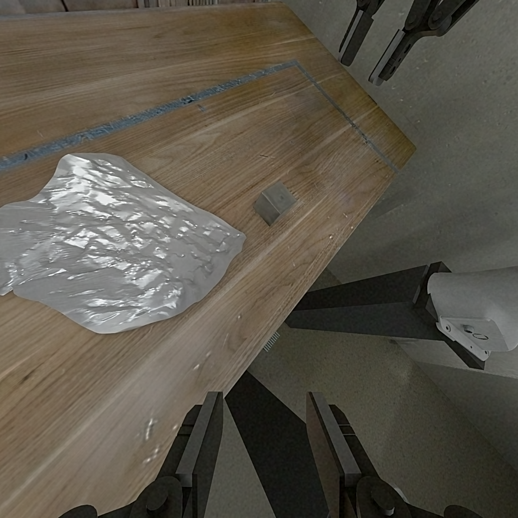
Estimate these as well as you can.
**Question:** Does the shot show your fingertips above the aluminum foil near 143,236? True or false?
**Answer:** False.

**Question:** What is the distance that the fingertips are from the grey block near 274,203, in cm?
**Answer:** 30.9 cm in a straight line.

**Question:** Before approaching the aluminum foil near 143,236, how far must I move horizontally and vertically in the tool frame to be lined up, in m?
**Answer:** Shift 0.184 m to the left and 0.105 m up.

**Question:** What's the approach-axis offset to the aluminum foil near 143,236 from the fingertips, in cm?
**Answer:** 21.1 cm ahead.

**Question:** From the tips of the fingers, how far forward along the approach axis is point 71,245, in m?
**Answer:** Around 0.170 m forward.

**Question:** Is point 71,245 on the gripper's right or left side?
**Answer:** Left for point 71,245.

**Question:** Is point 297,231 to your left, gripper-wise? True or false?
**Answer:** False.

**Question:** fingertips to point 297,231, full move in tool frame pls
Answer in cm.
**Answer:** In the gripper's frame, the offset from the fingertips to point 297,231 is 8.1 cm to the right, 12.7 cm up and 32.3 cm forward.

